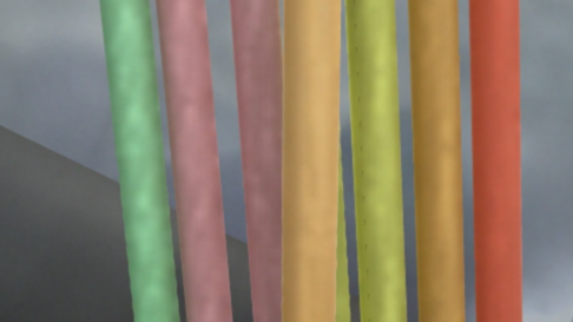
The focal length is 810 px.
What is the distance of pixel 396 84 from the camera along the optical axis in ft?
0.321

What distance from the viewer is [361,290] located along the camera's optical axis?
103mm

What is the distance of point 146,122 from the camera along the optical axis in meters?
0.099

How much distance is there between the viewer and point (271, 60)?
3.80 inches

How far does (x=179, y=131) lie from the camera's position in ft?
0.322

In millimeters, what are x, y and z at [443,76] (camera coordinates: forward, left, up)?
(95, -19, 10)

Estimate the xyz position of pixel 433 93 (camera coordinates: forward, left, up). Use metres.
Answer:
(0.096, -0.017, 0.008)

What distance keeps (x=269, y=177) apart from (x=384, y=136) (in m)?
0.015

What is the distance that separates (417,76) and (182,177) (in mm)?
31

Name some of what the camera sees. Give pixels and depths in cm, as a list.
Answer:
- yellow rod (381, 198): 9.9 cm

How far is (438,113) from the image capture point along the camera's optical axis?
96 millimetres

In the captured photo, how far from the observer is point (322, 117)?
8.3 cm

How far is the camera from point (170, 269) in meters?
0.103

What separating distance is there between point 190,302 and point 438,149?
0.037 metres
